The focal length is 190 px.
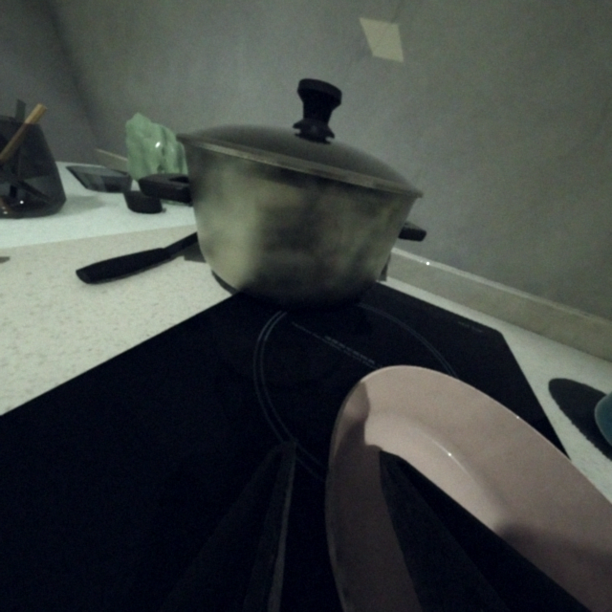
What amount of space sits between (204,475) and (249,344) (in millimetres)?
85

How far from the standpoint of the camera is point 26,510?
7.5 centimetres

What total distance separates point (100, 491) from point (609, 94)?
49.6cm

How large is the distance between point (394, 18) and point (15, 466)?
501 millimetres

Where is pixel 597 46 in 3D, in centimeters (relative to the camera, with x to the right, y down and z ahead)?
(27.5, -24.5, 17.6)

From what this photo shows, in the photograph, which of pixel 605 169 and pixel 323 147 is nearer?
pixel 323 147

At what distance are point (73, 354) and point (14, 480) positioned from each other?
7.5 cm

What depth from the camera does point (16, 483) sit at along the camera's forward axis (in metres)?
0.080

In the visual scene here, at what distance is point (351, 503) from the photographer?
92mm

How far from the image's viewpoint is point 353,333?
0.198 metres

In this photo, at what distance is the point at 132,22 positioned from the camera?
0.383 m

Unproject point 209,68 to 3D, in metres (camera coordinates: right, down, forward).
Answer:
(-0.181, -0.447, 0.350)

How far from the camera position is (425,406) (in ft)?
0.396

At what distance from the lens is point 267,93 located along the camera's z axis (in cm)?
32.3

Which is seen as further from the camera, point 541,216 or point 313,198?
point 541,216

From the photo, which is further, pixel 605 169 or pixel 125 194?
pixel 125 194

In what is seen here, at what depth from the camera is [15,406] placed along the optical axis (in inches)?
4.04
